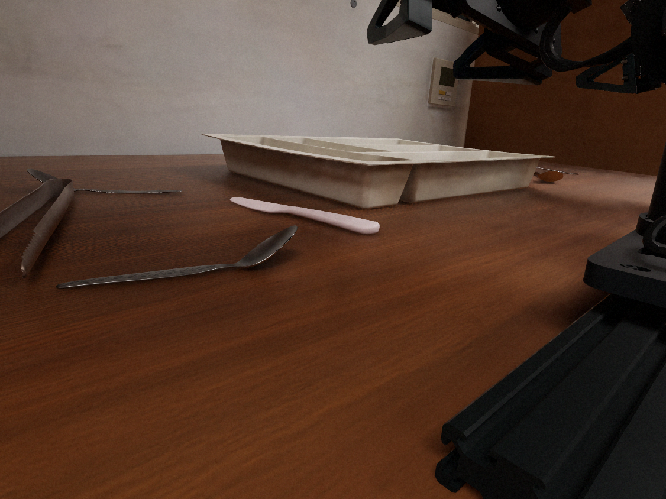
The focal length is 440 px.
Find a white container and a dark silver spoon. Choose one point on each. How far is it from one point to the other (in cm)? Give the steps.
White container: at (373, 179), depth: about 44.0 cm
Dark silver spoon: at (276, 239), depth: about 28.4 cm
Difference across the image: about 9.5 cm
Depth difference = 44.0 - 28.4 = 15.6 cm
Total distance = sqrt(difference across the image^2 + depth difference^2) = sqrt(9.5^2 + 15.6^2) = 18.3 cm
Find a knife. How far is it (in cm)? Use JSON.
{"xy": [343, 223], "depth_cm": 37.1}
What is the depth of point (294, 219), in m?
0.396
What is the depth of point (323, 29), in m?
0.955
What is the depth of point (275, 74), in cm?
90.0
